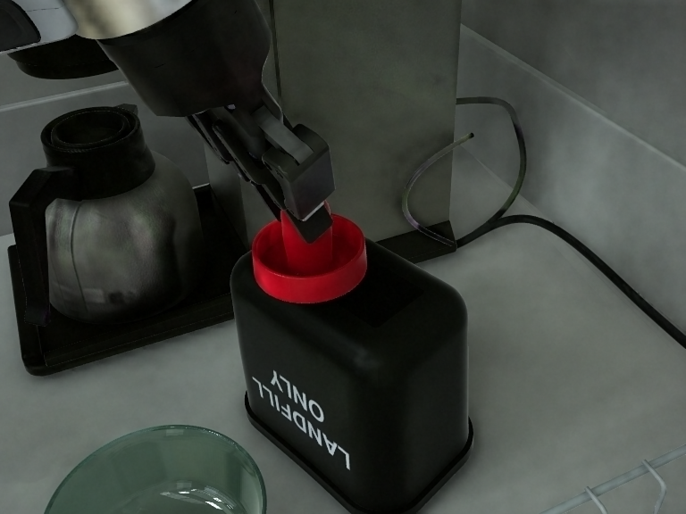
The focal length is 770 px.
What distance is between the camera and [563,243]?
0.838m

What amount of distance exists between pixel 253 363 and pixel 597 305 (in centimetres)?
35.8

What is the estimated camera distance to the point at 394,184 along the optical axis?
2.446 ft

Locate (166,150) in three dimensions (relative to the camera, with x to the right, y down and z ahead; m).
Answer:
(-0.211, -0.127, 0.917)

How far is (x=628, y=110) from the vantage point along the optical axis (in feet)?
2.372

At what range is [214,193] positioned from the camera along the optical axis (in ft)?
2.820

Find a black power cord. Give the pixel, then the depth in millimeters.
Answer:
(670, 330), 713 millimeters

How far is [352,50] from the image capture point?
646 millimetres

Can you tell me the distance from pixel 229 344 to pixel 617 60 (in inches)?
17.84

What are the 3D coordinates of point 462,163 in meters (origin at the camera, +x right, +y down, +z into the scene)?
(0.152, -0.119, 0.979)

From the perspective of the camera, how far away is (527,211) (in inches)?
35.01

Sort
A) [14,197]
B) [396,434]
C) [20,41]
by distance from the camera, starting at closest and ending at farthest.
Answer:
[20,41], [396,434], [14,197]

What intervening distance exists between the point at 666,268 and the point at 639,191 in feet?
0.250

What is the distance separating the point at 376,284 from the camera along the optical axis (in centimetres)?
53.4

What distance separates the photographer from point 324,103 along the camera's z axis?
2.177 feet

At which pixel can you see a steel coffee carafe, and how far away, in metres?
(109, 197), 0.689 metres

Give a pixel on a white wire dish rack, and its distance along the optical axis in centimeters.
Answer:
(560, 509), 46.4 centimeters

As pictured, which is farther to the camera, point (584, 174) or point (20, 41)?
point (584, 174)

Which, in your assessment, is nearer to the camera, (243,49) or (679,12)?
(243,49)

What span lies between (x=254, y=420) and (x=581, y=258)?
395mm
